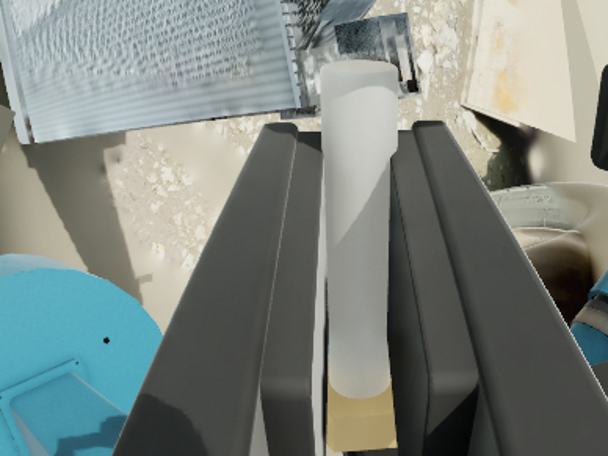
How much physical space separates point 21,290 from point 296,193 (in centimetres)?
109.5

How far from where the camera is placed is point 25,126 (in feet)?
3.852

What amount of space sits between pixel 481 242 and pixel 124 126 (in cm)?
85.2

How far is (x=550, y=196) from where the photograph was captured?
1.865 metres

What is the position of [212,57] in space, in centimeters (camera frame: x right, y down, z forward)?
(-9.8, -17.9, 63.5)

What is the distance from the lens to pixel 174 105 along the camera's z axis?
723 millimetres

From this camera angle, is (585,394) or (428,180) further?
(428,180)

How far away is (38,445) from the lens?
0.885 metres

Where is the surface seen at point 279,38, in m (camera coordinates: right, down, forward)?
(-0.023, -0.172, 0.549)

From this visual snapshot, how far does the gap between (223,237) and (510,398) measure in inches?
1.01

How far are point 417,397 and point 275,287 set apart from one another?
0.012 metres

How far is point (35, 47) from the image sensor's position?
3.414ft

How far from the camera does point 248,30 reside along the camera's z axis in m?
0.578

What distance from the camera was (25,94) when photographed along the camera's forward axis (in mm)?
1155

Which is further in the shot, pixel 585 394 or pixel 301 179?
pixel 301 179

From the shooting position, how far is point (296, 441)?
0.038 m

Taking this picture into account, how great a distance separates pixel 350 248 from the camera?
0.066 metres

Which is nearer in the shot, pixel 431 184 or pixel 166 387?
pixel 166 387

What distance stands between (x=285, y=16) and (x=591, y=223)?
1211mm

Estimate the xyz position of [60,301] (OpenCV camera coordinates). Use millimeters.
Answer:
(-443, 137, 1074)
